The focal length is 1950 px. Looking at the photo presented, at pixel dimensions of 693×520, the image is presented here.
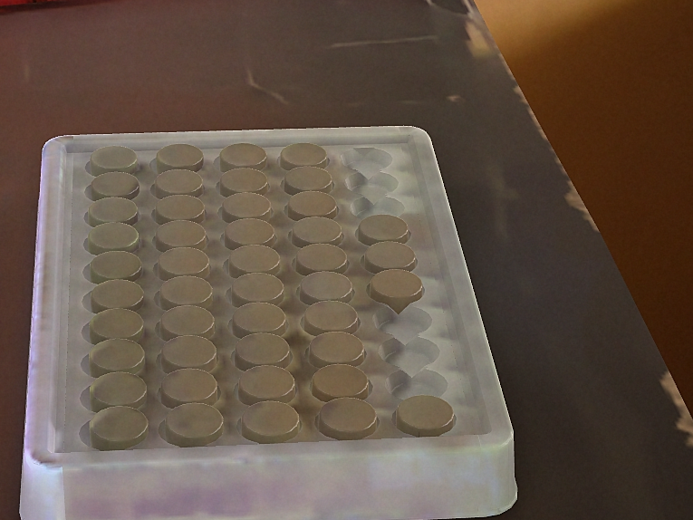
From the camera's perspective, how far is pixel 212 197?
1.481 feet

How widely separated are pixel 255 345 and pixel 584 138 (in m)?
0.856

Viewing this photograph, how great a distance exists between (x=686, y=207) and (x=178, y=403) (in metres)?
0.930

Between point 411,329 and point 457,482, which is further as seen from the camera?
point 411,329

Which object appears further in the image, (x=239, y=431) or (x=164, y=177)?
(x=164, y=177)

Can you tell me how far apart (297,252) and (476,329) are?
50mm

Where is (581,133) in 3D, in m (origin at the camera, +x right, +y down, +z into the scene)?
(0.148, -0.080, 1.229)

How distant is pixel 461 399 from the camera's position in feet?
1.271

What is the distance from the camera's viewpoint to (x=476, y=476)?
14.72 inches

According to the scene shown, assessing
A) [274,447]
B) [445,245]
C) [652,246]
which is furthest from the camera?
[652,246]

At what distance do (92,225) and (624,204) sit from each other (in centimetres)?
85.8

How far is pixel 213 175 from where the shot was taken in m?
0.460

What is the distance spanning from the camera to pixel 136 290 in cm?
41.4

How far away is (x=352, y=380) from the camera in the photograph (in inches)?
15.30

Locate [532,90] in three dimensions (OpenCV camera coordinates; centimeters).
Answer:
(11.5, -10.5, 120.8)

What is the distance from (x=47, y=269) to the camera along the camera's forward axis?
0.420 meters

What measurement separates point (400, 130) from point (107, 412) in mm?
130

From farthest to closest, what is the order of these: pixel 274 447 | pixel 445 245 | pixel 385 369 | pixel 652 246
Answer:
1. pixel 652 246
2. pixel 445 245
3. pixel 385 369
4. pixel 274 447

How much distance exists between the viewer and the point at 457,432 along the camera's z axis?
0.378m

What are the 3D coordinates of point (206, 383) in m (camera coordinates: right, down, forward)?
(-0.028, 0.025, 0.387)

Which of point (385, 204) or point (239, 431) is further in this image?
point (385, 204)

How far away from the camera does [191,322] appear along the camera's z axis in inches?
15.93

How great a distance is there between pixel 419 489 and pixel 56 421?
0.072 metres
